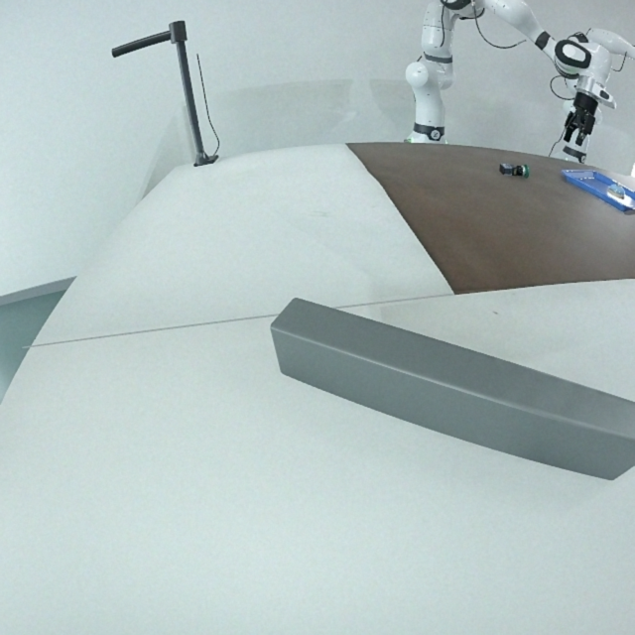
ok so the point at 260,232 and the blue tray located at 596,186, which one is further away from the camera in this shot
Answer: The blue tray located at 596,186.
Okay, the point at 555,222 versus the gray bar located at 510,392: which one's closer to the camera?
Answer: The gray bar located at 510,392.
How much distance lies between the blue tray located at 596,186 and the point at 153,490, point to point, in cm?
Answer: Around 130.1 cm.
